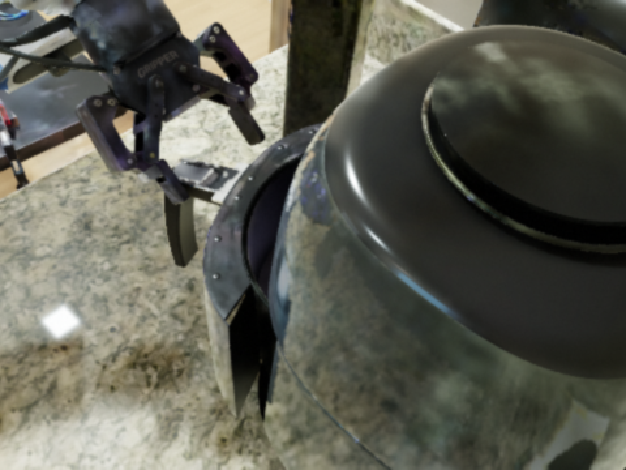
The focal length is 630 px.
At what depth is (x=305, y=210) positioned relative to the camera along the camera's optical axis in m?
0.330

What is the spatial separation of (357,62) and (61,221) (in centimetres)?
35.6

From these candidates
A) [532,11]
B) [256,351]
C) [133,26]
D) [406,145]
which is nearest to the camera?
[406,145]

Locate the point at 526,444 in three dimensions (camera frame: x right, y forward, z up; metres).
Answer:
(0.098, 0.287, -0.097)

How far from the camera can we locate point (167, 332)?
0.600 metres

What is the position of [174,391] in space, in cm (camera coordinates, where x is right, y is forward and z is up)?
(-12.3, 56.4, -13.9)

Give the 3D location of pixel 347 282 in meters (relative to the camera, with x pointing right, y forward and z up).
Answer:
(0.017, 0.307, -0.023)

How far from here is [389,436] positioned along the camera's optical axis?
34.7 cm

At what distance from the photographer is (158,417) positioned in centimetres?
54.8

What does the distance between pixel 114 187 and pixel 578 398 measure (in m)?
0.567

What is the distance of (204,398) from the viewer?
1.844ft

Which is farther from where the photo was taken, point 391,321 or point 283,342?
point 283,342

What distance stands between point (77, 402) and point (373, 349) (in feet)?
1.126

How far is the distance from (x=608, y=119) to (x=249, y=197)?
0.906 feet

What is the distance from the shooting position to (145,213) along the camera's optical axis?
2.250 ft

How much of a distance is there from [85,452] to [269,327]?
7.88 inches

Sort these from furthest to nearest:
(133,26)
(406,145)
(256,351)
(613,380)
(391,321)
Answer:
1. (256,351)
2. (133,26)
3. (406,145)
4. (391,321)
5. (613,380)

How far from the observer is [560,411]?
0.878 ft

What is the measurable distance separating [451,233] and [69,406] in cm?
40.7

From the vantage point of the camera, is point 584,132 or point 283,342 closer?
point 584,132

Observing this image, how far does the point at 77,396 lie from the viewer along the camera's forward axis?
1.817ft

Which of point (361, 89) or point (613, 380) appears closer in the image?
point (613, 380)

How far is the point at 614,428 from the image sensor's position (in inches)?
10.80
